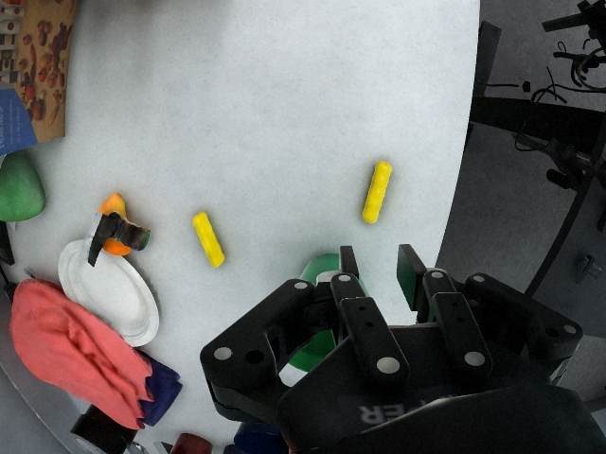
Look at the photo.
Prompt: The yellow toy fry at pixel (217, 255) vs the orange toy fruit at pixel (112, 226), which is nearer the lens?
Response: The orange toy fruit.

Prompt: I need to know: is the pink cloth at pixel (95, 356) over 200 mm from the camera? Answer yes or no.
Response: Yes.

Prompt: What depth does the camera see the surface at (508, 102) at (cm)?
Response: Around 56.7 cm.

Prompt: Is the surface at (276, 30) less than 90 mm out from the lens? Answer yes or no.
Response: No.

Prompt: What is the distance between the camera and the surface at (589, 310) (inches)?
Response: Around 13.0 in.

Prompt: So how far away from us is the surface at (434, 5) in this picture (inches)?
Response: Around 7.2 in.

